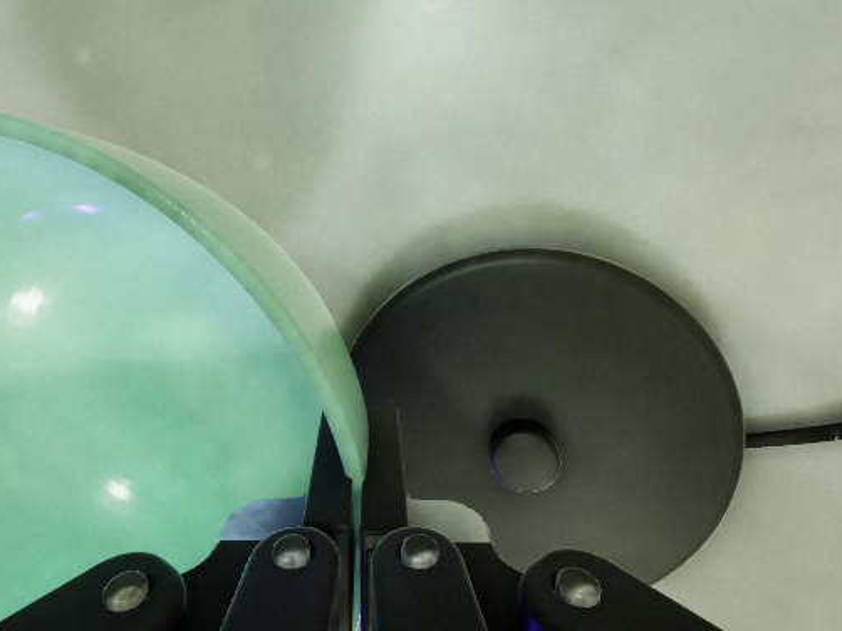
> Based on this wrist cam shot, is the black power cord left of where the TCP is now? Answer yes or no.
No.
> How far is it, along the gripper's heading, from the fingertips to the black power cord (centimetres)? Just the number.
7.3
